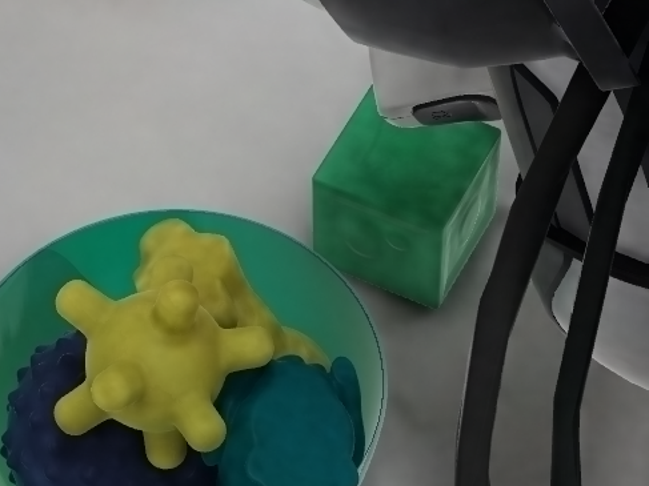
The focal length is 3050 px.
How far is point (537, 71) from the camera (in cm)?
72.6
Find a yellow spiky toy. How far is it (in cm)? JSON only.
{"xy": [161, 360], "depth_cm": 101.1}
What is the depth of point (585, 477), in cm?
113.1
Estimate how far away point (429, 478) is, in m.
1.133
